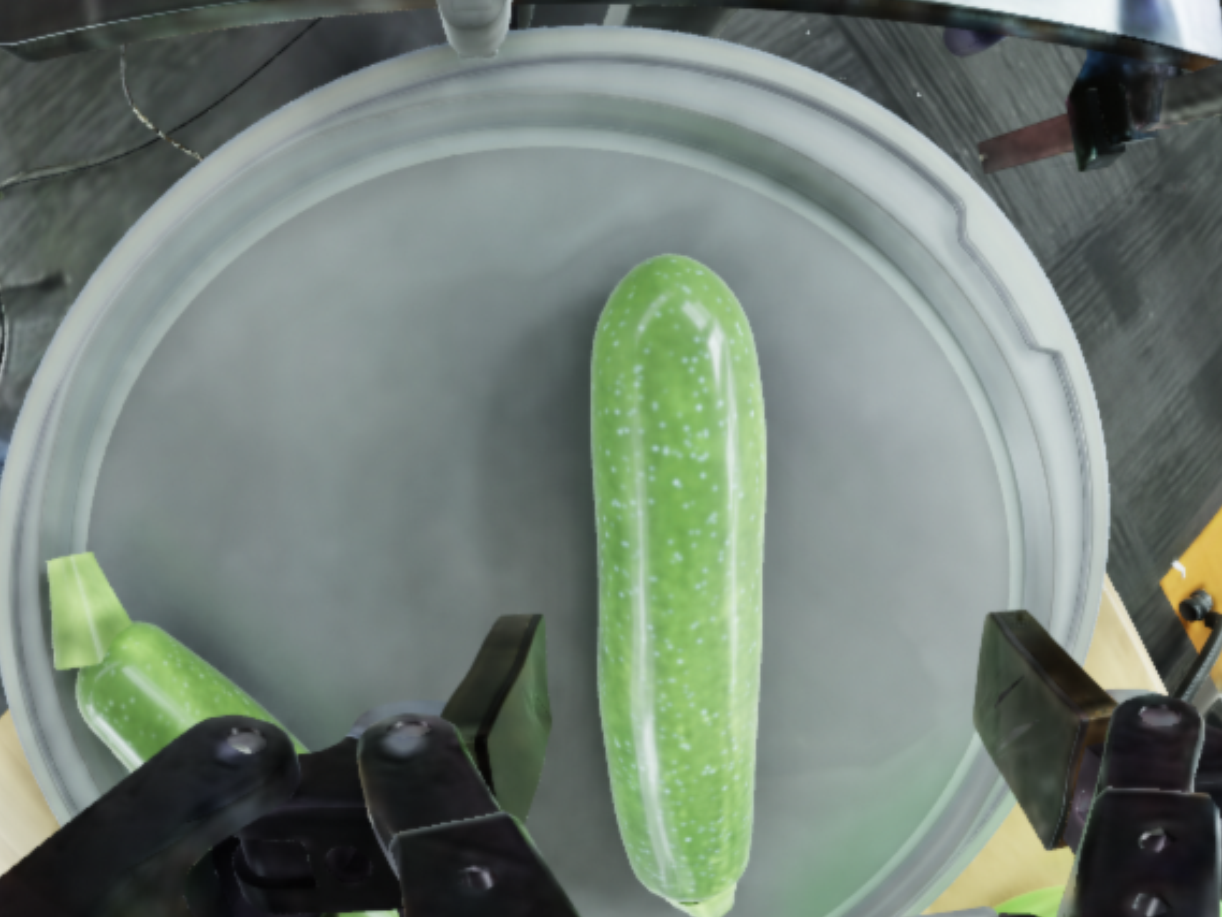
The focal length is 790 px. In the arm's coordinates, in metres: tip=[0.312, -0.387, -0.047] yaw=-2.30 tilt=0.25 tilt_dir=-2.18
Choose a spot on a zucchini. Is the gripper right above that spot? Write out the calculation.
Zucchini: at (688, 417)
Where the gripper would land: (706, 574)
Gap right in the image ≈ -0.004 m
Gap up in the image ≈ 0.036 m
Image right, in the arm's axes = (cos(yaw), sin(yaw)) = (cos(-2.30), sin(-2.30)) = (-0.666, -0.746)
Image up, in the arm's axes = (-sin(yaw), cos(yaw)) = (0.746, -0.666)
Move = gap right · image right + gap up · image up = -0.004 · (-0.666, -0.746) + 0.036 · (0.746, -0.666) = (0.030, -0.021) m
Goal = tip + move = (0.312, -0.387) + (0.030, -0.021) = (0.342, -0.408) m
Length of the move = √(0.030² + (-0.021)²) = 0.037 m
Lined up (within 0.02 m)? 0.037 ≥ 0.02, so no
